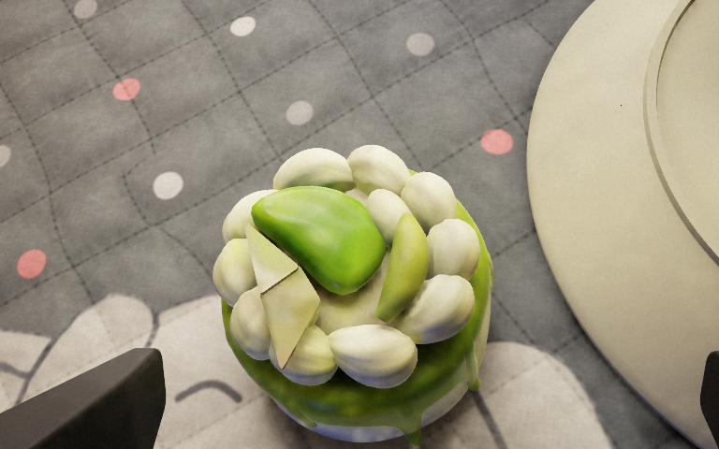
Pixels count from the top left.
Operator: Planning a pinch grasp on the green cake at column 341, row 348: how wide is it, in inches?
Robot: 2.4 in
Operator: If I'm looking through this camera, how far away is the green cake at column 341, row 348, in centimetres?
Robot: 14.1 cm
